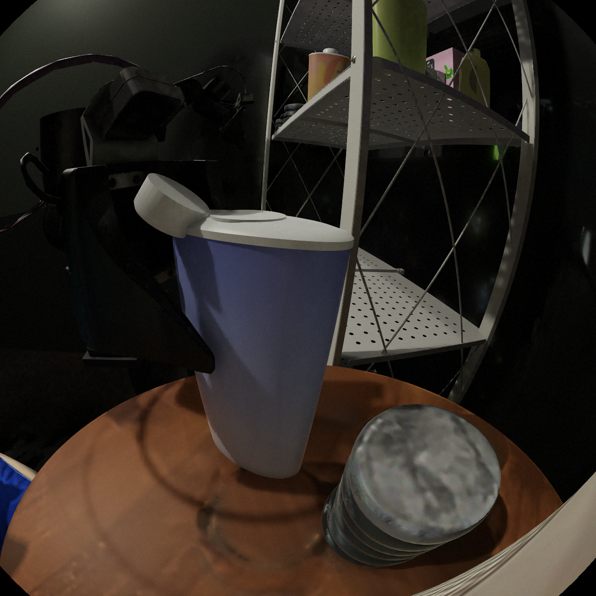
Checking: how far is the blue bottle at (295, 283) from point (279, 451) in centimetres? Answer in JSON. -> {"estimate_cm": 12.3}
From the camera's viewpoint, is point (279, 451) closer in than the blue bottle at (295, 283)? Answer in JSON. -> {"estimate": false}
Camera-to-point (85, 237) range in centimetres? Answer in JSON. -> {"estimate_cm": 9.7}
Estimate depth: point (243, 332). Report lengths in centimetres. Answer in JSON. -> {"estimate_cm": 12.4}
depth of point (387, 43)
Report lengths in centimetres. Answer in JSON. -> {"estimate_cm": 23.8}
Estimate the distance that separates point (243, 332) and point (85, 237). Report lengths in centimetres. Answer in JSON. -> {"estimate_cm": 8.9}
i need the depth for point (490, 480)
Report lengths in centimetres. Answer in JSON. -> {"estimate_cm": 8.7}
